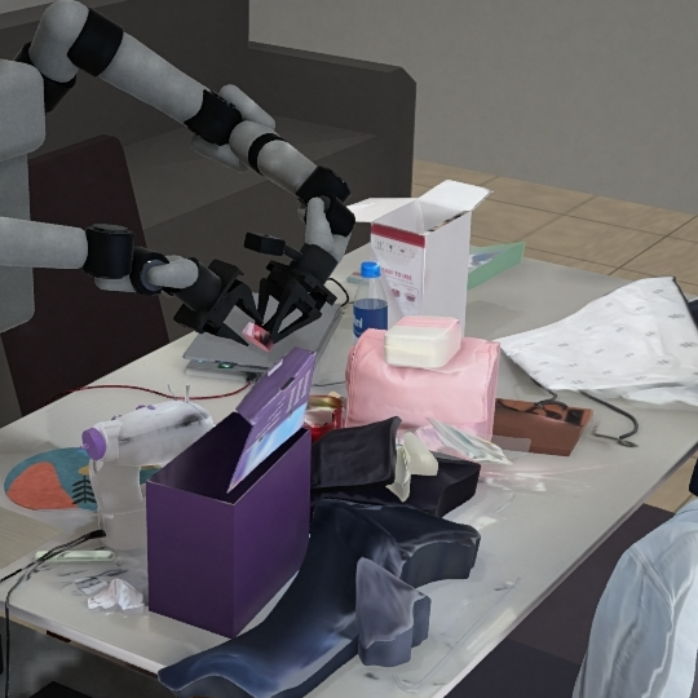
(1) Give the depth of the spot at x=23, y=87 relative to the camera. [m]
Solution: approximately 2.46 metres
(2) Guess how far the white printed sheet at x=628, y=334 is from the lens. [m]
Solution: approximately 2.86 metres
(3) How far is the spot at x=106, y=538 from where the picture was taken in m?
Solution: approximately 2.22 metres
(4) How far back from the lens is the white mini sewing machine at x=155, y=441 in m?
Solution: approximately 2.17 metres
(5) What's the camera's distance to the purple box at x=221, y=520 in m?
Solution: approximately 1.97 metres
